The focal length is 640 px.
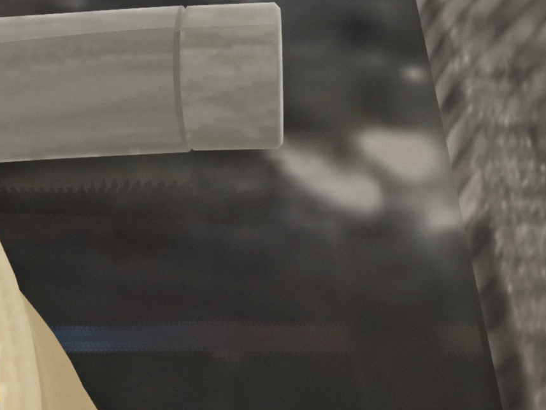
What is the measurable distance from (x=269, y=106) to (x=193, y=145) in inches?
0.81

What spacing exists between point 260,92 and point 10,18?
6.2 cm

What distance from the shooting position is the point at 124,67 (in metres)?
0.13

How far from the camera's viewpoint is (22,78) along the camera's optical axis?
0.432 ft

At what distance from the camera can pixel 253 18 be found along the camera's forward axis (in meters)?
0.13

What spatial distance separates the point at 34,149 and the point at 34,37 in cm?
2.4

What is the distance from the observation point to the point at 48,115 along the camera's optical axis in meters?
0.13

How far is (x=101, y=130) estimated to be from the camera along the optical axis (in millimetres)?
135

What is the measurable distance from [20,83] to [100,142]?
0.02 m

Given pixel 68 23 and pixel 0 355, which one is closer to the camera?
pixel 0 355

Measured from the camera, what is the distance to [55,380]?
69mm

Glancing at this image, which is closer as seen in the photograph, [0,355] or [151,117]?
[0,355]

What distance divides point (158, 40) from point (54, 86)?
0.078ft

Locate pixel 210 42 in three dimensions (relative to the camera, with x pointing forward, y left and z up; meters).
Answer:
(0.131, 0.013, 0.033)

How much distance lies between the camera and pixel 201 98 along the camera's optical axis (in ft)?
0.43

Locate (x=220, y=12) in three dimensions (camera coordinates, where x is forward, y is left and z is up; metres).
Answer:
(0.135, 0.011, 0.041)

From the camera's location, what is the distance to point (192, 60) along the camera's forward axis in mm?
130

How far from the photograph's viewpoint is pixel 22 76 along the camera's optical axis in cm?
13.2

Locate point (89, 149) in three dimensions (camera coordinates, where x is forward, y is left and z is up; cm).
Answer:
(14.1, 4.1, 1.2)

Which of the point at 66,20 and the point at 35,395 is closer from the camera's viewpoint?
the point at 35,395
